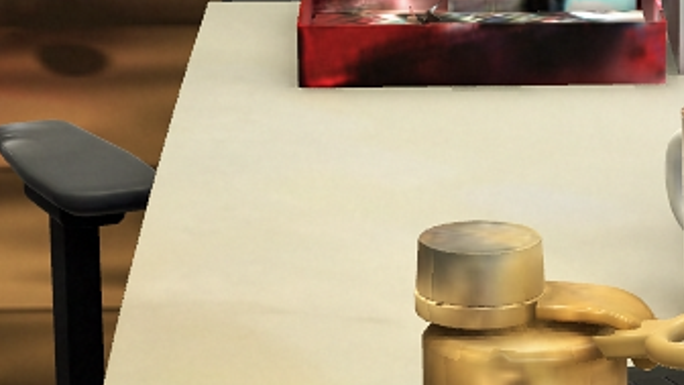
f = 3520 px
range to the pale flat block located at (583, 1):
257.0 centimetres
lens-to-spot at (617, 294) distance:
111.8 centimetres
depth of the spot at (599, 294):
111.5 centimetres
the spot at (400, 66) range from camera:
243.0 centimetres
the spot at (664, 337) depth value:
108.8 centimetres
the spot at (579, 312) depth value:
109.9 centimetres
